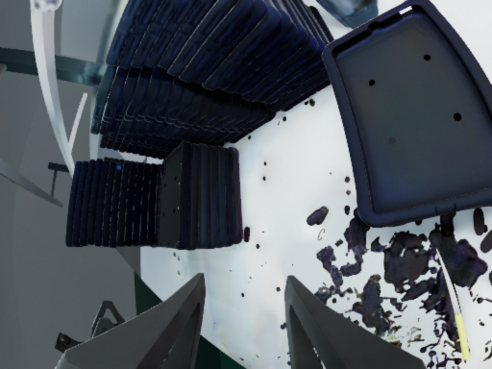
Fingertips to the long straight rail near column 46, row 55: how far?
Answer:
40.9 centimetres
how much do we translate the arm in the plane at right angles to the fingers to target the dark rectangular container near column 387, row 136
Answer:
12.3 centimetres right / 6.6 centimetres up
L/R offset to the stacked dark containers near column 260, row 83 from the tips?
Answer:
1.8 centimetres right
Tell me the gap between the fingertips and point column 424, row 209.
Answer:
13.4 centimetres
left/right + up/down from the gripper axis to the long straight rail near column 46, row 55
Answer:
31.2 centimetres left / 20.5 centimetres up
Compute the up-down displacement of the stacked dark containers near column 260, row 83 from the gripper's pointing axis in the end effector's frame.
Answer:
12.2 centimetres up
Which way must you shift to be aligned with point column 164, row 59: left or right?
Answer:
left
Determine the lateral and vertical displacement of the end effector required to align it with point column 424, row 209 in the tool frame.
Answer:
12.8 centimetres right / 2.3 centimetres up
